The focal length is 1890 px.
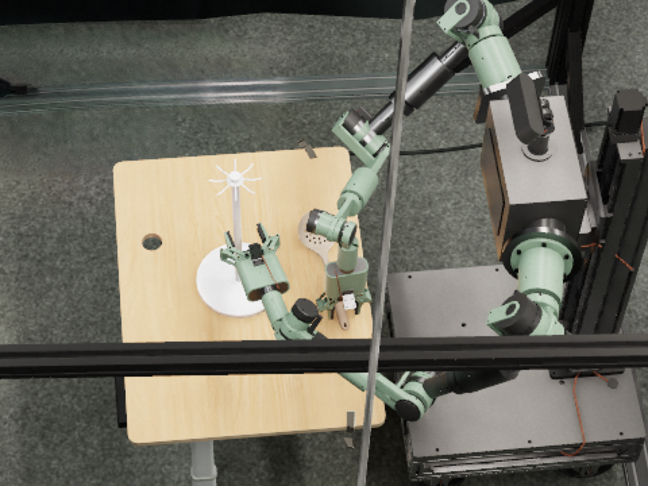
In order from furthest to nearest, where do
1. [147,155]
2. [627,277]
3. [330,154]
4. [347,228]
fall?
1. [147,155]
2. [330,154]
3. [627,277]
4. [347,228]

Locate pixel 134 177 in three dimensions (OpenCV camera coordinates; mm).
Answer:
(-476, -164, 4727)

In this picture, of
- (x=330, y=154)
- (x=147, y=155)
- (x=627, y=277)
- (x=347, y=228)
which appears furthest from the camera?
(x=147, y=155)

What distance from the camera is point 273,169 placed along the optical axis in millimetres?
4753

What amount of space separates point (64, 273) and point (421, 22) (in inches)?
54.77

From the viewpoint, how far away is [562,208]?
156.14 inches

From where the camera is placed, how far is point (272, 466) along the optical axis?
4.975 metres

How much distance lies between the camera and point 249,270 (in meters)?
4.210

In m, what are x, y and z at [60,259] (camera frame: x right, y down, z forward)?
(-0.744, 0.048, 5.309)

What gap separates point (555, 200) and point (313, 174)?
37.72 inches

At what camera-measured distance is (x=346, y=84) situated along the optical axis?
5654mm

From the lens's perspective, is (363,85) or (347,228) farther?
(363,85)

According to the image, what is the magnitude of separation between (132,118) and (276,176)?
3.210 feet

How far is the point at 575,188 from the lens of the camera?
12.982 feet

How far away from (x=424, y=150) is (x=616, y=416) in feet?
3.928

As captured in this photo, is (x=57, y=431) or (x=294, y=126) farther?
(x=294, y=126)

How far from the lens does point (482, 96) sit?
412.9cm

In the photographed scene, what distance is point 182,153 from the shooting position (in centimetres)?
552.3

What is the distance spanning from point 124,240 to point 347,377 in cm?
83.3

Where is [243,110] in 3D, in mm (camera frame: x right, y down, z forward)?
(-239, -396, 5616)

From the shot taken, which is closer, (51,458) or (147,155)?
(51,458)

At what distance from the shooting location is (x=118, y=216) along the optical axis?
466.1 centimetres

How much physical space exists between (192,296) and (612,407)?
1.076 meters
